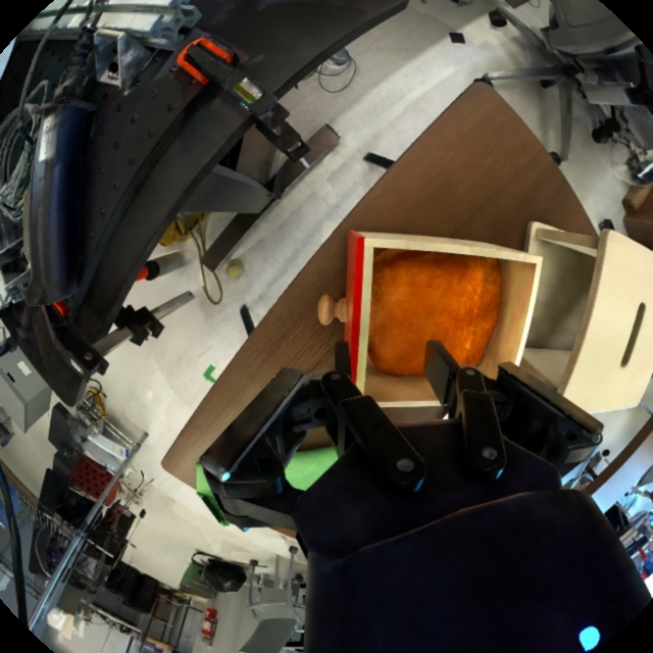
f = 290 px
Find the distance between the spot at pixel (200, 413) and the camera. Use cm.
31.6
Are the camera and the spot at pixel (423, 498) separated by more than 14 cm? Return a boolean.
false
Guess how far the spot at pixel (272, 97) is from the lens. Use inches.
5.0
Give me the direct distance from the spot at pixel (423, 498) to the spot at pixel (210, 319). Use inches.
41.9
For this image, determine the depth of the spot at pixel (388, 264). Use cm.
19.5
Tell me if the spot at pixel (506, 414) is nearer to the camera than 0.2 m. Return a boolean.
true
